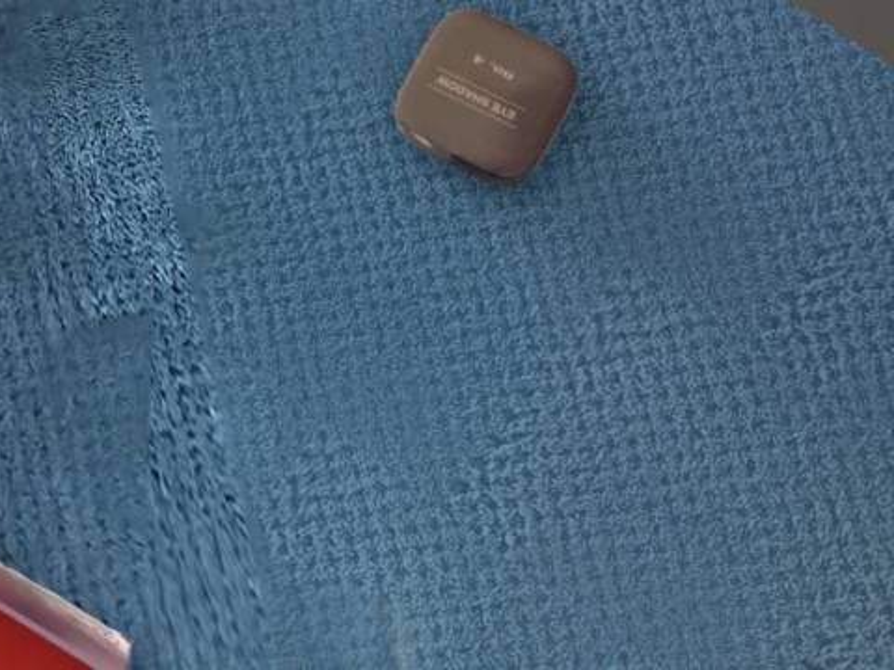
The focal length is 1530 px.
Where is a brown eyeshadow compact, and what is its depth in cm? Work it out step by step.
Location: (509, 105)
Opposite edges: (415, 62), (556, 132)
Size in the image = sqrt((556 - 415)^2 + (132 - 62)^2) = 157 px
Actual size ≈ 5.3 cm
Distance from the camera = focal length * actual size / size in the image = 1530 * 5.3 / 157 = 51.6 cm
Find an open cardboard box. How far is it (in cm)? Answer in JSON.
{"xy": [62, 622], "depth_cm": 49.0}
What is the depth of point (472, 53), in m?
0.516
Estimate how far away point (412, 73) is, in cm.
51.8
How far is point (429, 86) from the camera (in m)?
0.516
